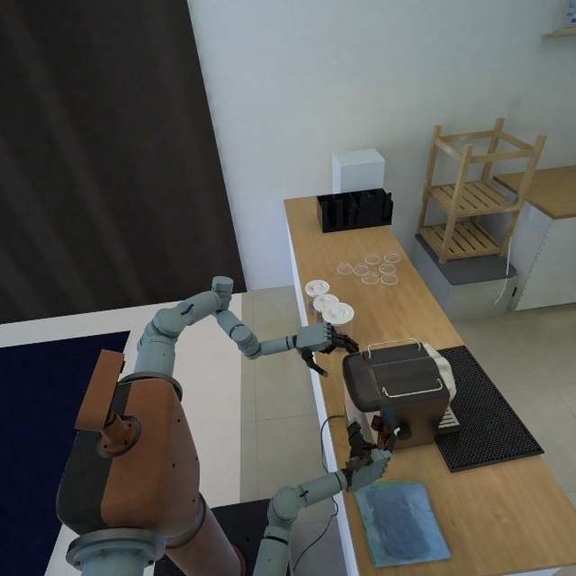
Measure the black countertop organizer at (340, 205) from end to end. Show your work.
Actual size: about 46.7 cm
Edges: (316, 215), (393, 205)
Size in the image = sqrt((393 - 316)^2 + (215 - 205)^2) = 78 px
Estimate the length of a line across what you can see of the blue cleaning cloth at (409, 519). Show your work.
Actual size: about 20.0 cm
Edges: (364, 532), (434, 513)
Size in the image = sqrt((434 - 364)^2 + (532 - 513)^2) = 73 px
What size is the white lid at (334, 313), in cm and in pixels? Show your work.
Actual size: about 12.2 cm
Edges: (322, 313), (353, 313)
Size in the image = 353 - 322 = 31 px
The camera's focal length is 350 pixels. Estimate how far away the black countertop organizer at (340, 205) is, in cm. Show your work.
Distance = focal length * actual size / size in the image = 350 * 46.7 / 78 = 209.6 cm
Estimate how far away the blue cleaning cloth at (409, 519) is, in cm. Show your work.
Distance = focal length * actual size / size in the image = 350 * 20.0 / 73 = 95.9 cm
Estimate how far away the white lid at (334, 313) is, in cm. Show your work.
Distance = focal length * actual size / size in the image = 350 * 12.2 / 31 = 137.7 cm
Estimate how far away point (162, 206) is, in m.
2.571
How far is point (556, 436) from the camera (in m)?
1.919
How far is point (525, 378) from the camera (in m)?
2.212
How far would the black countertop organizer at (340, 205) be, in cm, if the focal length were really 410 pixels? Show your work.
Distance = focal length * actual size / size in the image = 410 * 46.7 / 78 = 245.5 cm
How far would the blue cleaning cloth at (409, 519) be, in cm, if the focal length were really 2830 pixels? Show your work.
Distance = focal length * actual size / size in the image = 2830 * 20.0 / 73 = 775.3 cm
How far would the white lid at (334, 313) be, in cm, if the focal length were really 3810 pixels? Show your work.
Distance = focal length * actual size / size in the image = 3810 * 12.2 / 31 = 1499.4 cm
